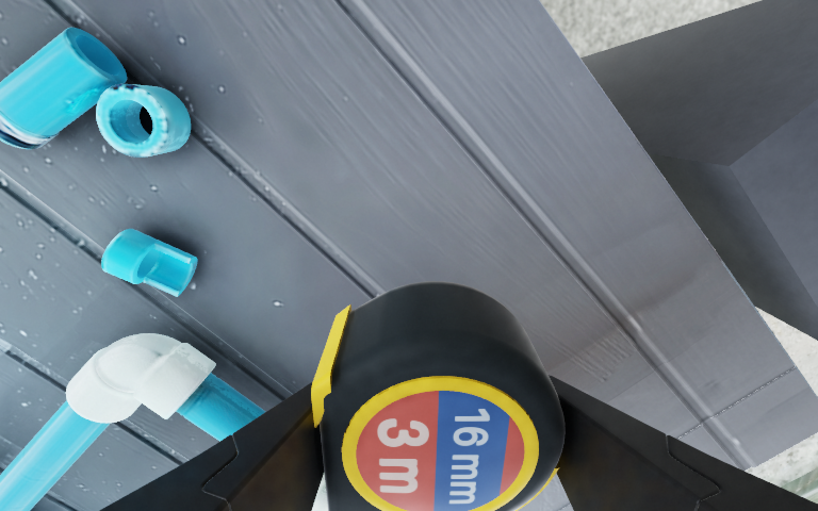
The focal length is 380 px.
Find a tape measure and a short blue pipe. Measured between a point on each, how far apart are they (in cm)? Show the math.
Tape measure: pixel (428, 358), depth ≈ 7.4 cm
Short blue pipe: pixel (175, 116), depth ≈ 14.9 cm
Offset in the image plane ≈ 12.0 cm
Depth offset = 14.9 - 7.4 = 7.5 cm
Distance = sqrt(offset in the image plane^2 + depth offset^2) = sqrt(12.0^2 + 7.5^2) = 14.2 cm
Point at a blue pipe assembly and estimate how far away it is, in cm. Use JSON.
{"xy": [120, 389], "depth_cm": 16.6}
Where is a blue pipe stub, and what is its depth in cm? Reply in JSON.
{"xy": [50, 80], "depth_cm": 13.5}
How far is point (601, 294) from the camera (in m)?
0.192
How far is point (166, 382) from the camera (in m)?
0.166
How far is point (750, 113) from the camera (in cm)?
18.8
